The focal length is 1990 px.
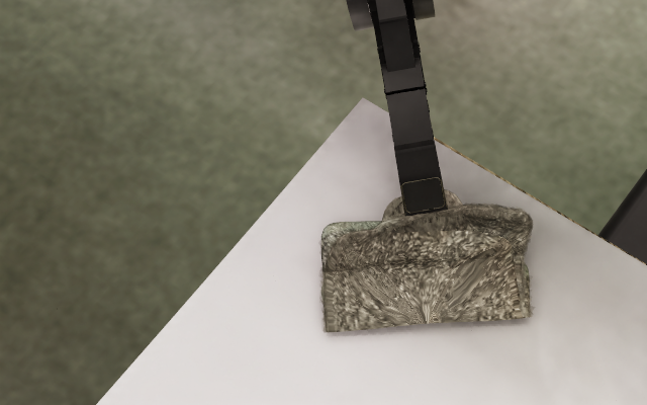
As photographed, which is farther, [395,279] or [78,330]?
[78,330]

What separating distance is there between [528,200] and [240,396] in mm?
234

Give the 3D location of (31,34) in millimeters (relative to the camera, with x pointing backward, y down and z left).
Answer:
(-2177, -183, 319)

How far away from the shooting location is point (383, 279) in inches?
49.96

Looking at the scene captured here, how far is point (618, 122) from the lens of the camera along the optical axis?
6.881ft

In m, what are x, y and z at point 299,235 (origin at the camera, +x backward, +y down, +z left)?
(-1.304, 0.022, 0.016)

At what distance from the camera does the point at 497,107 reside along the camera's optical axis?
211.1cm

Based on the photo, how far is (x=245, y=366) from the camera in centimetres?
125.3

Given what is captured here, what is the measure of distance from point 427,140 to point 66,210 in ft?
2.912

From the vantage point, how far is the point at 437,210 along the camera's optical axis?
1251 mm

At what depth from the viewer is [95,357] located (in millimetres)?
1963

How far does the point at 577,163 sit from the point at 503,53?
159mm

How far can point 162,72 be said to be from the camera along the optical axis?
2.146 meters

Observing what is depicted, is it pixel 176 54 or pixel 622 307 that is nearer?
pixel 622 307

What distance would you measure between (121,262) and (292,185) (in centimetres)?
72.3

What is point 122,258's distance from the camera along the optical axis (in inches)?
79.63

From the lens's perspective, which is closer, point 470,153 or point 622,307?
point 622,307
